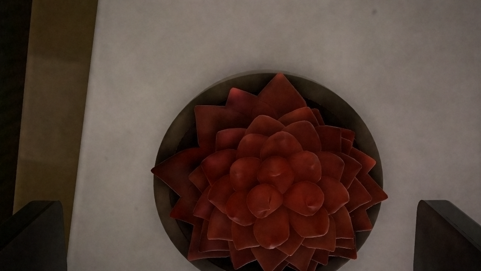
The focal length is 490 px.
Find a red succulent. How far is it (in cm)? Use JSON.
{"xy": [258, 175], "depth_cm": 11.4}
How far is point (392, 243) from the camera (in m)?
0.188
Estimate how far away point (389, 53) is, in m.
0.173
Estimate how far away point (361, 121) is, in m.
0.125
